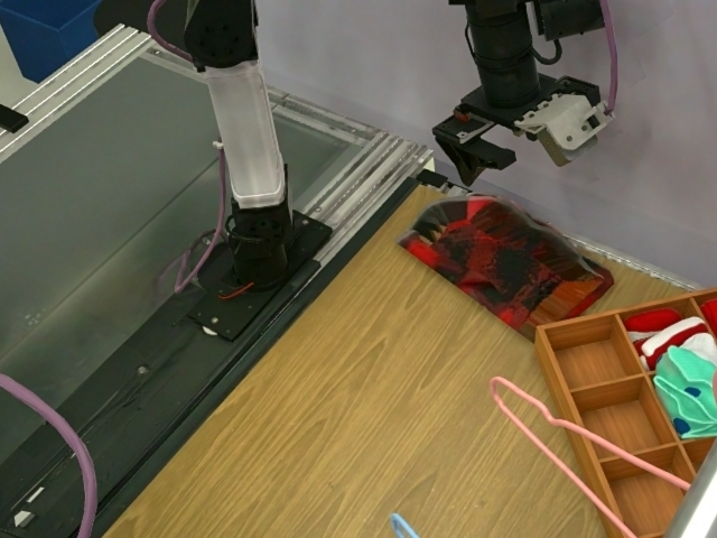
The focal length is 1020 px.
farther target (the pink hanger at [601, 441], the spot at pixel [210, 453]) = spot at pixel [210, 453]
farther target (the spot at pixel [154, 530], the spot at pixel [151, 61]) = spot at pixel [151, 61]
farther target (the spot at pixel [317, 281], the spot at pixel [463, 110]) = spot at pixel [317, 281]
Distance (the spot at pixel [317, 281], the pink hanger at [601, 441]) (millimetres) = 679
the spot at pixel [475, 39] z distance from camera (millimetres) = 978
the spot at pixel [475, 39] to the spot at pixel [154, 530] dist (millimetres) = 584
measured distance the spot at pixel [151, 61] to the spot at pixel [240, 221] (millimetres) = 555
